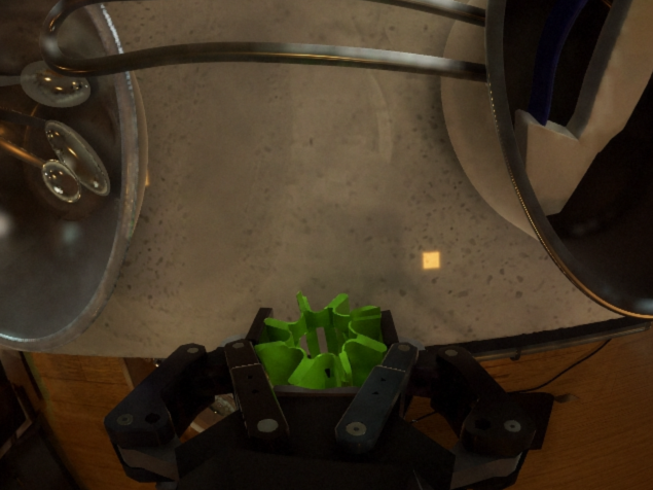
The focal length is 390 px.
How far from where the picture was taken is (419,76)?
192 millimetres

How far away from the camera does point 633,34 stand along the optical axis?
0.117 metres

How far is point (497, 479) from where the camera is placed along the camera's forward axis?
0.336 feet

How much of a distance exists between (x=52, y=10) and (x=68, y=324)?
0.136m

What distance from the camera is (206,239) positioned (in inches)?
8.73

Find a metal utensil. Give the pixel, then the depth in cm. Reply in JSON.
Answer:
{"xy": [56, 92], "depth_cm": 18.2}

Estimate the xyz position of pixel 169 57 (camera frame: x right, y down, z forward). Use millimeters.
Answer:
(-43, -51, 92)

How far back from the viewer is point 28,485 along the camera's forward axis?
114.3cm

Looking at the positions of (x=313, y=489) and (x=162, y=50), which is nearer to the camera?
(x=313, y=489)

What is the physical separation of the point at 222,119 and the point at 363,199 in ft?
0.293

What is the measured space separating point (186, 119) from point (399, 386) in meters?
0.176

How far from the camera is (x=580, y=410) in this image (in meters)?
1.307

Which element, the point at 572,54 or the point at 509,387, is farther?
the point at 509,387

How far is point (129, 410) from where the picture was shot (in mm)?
112

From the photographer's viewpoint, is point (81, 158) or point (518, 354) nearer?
point (81, 158)

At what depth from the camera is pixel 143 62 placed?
0.091 m

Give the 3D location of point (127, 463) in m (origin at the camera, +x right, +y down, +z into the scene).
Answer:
(-0.069, 0.073, 0.107)

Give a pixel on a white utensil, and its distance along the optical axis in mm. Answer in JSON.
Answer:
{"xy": [551, 151], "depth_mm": 160}

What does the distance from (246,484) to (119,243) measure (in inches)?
4.40
